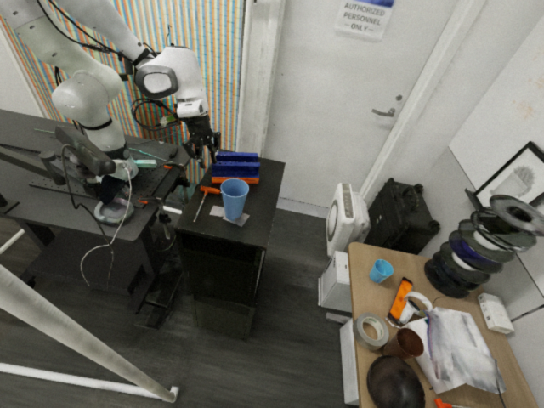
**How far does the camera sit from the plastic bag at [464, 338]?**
Approximately 0.89 m.

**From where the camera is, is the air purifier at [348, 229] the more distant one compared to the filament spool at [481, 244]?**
Yep.

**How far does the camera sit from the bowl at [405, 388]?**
Approximately 0.82 m.

